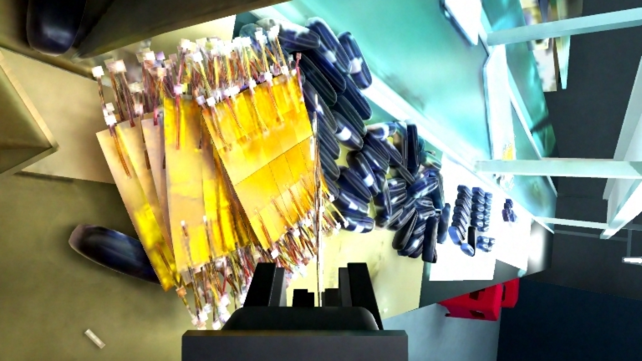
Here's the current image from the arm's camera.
In camera coordinates, the large orange cable sheet at <249, 123> has a depth of 35.5 cm.
The camera depth at the spot at pixel <163, 137> is 31.3 cm.
Of the two, the spot at pixel <218, 248> and the spot at pixel <468, 79>, the one nearest the camera is the spot at pixel <218, 248>.
From where the picture was taken, the spot at pixel <145, 149> is about 31.1 cm away.
The large orange cable sheet at <249, 123> lies at a distance from the spot at pixel <218, 248> of about 11.9 cm.
Of the two, the spot at pixel <113, 201> and the spot at pixel <399, 56>, the farther is the spot at pixel <399, 56>.
